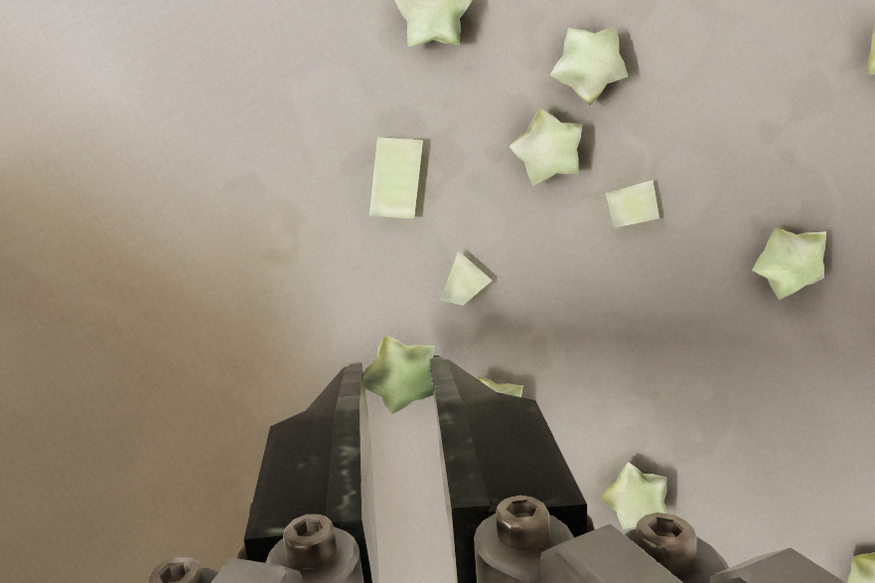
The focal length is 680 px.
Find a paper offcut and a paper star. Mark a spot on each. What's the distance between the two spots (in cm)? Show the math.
Paper offcut: at (632, 207), depth ≈ 15.0 cm
Paper star: at (406, 381), depth ≈ 12.9 cm
Gap across the image ≈ 6.2 cm
Depth gap = 15.0 - 12.9 = 2.1 cm
Distance = √(gap across the image² + depth gap²) = √(6.2² + 2.1²) = 6.5 cm
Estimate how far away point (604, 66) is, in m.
0.138
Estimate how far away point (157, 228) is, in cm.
15.4
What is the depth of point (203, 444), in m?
0.164
